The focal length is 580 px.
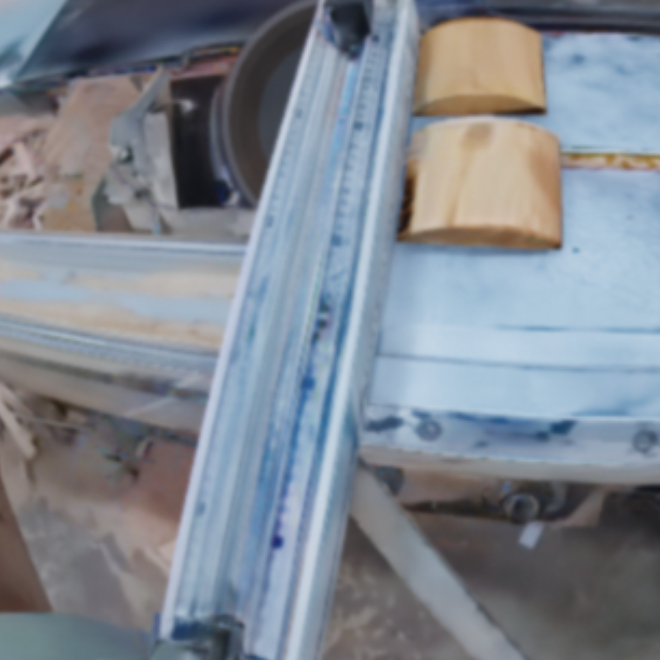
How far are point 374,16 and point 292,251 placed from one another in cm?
23.6

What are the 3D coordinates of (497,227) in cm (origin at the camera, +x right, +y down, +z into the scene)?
(12.1, -7.2, 40.1)

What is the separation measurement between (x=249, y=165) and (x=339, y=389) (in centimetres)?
38.2

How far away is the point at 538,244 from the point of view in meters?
0.409

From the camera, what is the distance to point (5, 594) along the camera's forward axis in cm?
92.2

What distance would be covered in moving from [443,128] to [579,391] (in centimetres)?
23.7

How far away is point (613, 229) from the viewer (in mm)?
402

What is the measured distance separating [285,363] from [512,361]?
0.157 meters

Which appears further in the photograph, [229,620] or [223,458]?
[223,458]

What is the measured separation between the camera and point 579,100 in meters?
0.449

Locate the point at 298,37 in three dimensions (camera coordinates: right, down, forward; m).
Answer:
(-0.035, -0.313, 0.566)

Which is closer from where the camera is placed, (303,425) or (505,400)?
(303,425)

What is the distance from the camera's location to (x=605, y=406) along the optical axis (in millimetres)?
363

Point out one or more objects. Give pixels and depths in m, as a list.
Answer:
- wooden block (479,57): 0.458 m

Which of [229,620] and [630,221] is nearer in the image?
[229,620]

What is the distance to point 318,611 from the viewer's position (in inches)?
13.20

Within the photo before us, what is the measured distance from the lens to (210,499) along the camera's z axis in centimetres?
34.2

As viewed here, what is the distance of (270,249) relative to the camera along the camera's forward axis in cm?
39.5
